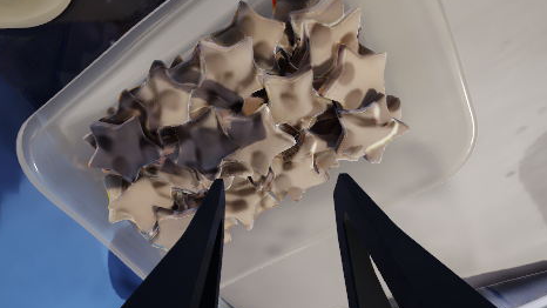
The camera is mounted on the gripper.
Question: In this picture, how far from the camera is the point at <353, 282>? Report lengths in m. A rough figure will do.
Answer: About 0.11 metres.

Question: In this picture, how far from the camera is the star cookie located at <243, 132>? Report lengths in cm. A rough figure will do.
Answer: 14 centimetres or so.

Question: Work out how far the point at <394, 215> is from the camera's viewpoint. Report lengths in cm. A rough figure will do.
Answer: The depth is 22 centimetres.

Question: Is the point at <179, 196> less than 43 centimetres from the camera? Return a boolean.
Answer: true

